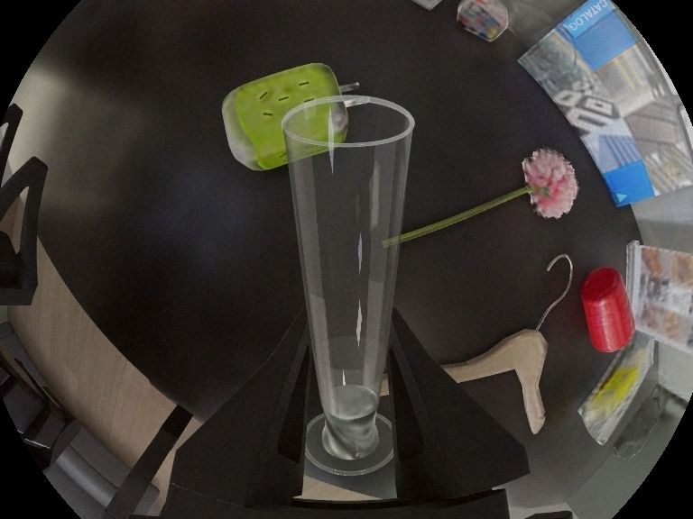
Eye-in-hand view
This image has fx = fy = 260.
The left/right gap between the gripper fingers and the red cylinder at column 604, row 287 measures twenty-nine centimetres to the right.
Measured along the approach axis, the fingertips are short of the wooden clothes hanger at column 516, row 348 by four centimetres.
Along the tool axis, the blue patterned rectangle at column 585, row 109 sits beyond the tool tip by seventeen centimetres.
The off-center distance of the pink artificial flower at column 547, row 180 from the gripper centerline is eighteen centimetres to the right.
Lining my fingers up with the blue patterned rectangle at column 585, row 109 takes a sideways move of twenty-seven centimetres to the right.
